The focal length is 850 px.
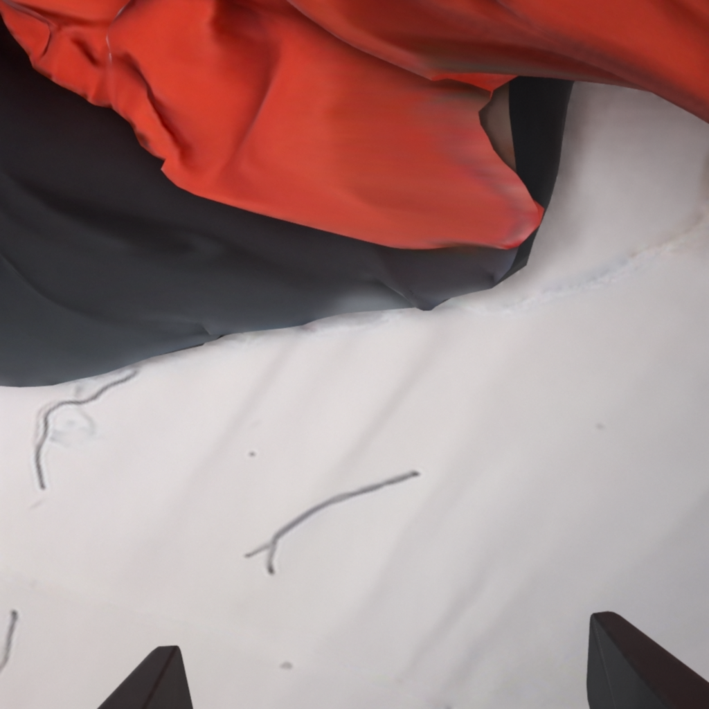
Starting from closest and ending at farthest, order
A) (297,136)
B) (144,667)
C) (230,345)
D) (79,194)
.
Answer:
(144,667) < (297,136) < (79,194) < (230,345)

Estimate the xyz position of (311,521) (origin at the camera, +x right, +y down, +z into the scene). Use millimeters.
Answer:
(-11, 42, 213)

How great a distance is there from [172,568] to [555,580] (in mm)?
98

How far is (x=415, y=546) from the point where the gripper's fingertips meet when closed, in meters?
0.11

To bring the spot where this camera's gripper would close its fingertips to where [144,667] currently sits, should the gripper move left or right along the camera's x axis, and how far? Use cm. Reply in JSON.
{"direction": "left", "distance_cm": 2.8}

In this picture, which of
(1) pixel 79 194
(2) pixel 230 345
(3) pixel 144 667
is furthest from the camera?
(2) pixel 230 345

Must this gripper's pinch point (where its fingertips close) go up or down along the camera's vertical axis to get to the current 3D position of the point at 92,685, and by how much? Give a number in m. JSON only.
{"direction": "down", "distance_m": 0.044}

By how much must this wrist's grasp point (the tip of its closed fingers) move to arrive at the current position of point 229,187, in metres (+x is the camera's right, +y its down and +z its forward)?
(-0.026, -0.068, 0.039)

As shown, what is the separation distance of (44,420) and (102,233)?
5.5cm

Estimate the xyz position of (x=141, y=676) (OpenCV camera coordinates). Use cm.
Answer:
(-2.4, 3.6, 9.5)

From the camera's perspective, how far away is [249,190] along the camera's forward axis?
0.483 ft

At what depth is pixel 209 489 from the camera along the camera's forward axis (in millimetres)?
210

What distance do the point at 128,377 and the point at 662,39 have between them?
5.54 inches

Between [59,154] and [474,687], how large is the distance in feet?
0.54

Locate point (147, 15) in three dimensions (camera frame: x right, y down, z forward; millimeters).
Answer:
(-34, -55, 139)

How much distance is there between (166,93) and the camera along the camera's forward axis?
14.2 centimetres

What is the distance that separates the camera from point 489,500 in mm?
216

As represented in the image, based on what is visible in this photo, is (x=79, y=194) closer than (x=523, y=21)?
No

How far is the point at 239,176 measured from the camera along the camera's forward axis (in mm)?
145

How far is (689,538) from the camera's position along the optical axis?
0.22 metres

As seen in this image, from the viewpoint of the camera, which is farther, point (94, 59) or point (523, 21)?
point (94, 59)

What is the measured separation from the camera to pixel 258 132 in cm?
14.0

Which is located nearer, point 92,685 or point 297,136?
point 297,136

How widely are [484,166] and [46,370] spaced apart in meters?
0.11

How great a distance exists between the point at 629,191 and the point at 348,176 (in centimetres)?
8.9

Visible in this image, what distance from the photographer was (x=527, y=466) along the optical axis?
0.706ft

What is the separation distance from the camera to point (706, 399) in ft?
0.71
